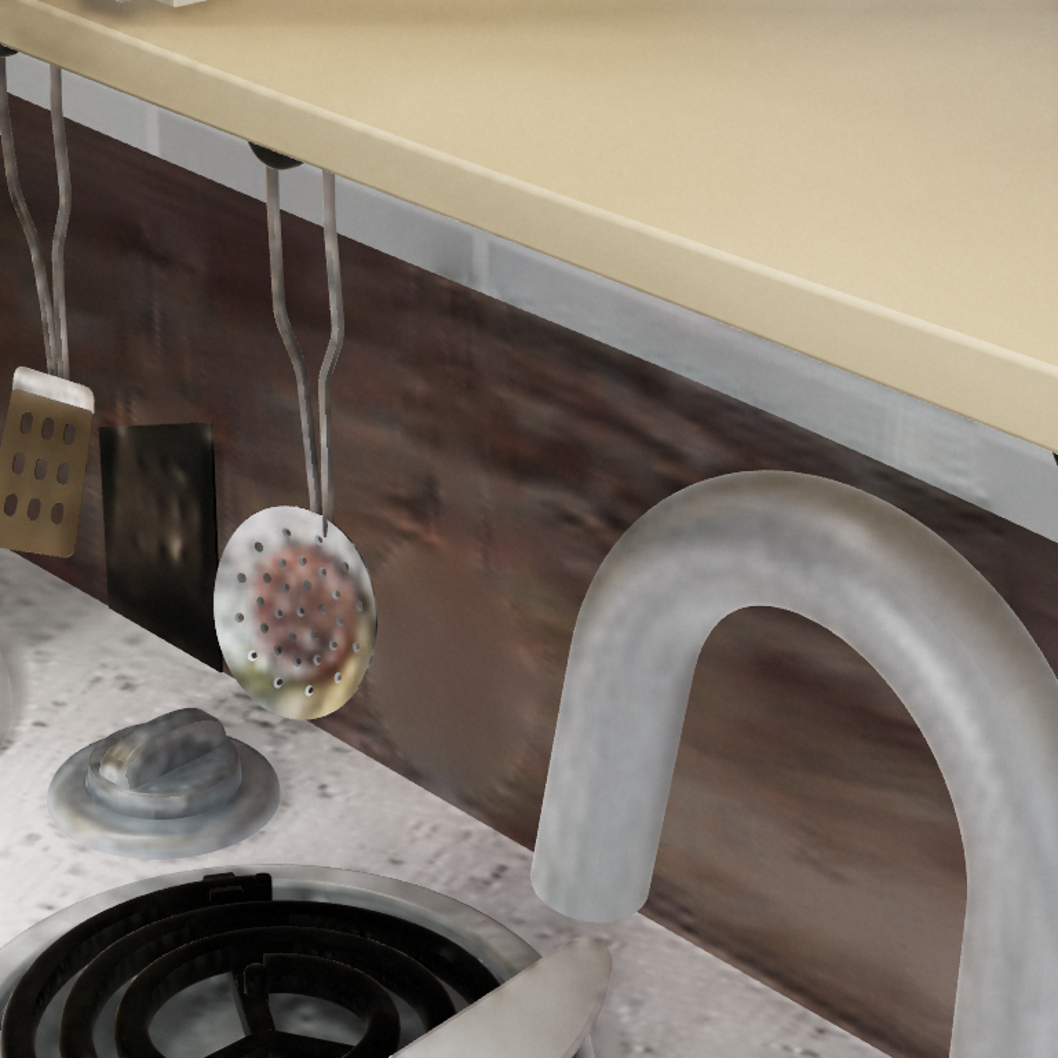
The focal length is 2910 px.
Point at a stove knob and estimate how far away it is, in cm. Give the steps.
Pixel: (143, 773)
Endpoints: (89, 794), (235, 746)
Size in the image = √((235 - 89)² + (794 - 746)²) = 154 px
Actual size ≈ 3.6 cm
Depth = focal length · actual size / size in the image = 2910 · 3.6 / 154 = 68.0 cm
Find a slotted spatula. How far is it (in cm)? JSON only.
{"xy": [69, 402], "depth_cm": 66.8}
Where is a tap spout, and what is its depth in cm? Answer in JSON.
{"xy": [960, 626], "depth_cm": 37.2}
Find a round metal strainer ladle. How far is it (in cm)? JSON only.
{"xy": [270, 559], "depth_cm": 62.1}
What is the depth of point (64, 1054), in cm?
57.6
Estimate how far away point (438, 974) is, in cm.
60.9
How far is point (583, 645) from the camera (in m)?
0.423
